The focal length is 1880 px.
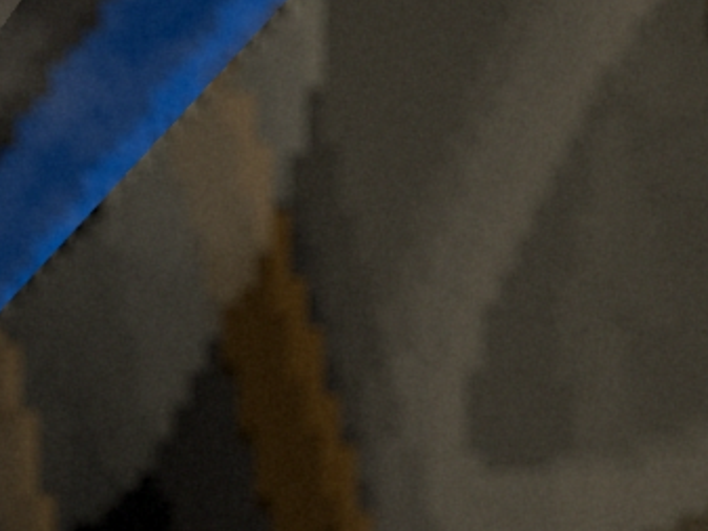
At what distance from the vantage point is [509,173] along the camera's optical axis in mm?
217

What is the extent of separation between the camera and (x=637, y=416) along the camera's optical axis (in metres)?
0.20

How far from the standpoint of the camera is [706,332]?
0.628 feet

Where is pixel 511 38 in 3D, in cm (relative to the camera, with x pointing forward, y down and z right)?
(21.6, -2.6, 1.8)

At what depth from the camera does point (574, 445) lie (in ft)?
0.69

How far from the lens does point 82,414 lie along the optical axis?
1.025 ft

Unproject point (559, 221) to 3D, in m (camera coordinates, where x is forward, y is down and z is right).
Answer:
(0.210, -0.005, 0.023)

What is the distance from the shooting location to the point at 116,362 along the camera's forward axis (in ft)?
0.99

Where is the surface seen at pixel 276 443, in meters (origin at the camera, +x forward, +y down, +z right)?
(0.262, 0.025, -0.011)

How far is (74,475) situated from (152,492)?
2.7cm

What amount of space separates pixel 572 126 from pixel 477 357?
0.03 metres

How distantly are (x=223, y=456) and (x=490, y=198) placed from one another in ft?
0.24

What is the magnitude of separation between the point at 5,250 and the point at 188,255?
0.04 m

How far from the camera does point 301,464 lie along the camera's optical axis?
0.26 metres

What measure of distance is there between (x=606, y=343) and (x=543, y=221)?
0.055ft

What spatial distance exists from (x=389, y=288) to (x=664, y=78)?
5.6cm

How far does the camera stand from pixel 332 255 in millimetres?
248

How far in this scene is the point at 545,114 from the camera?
211 millimetres
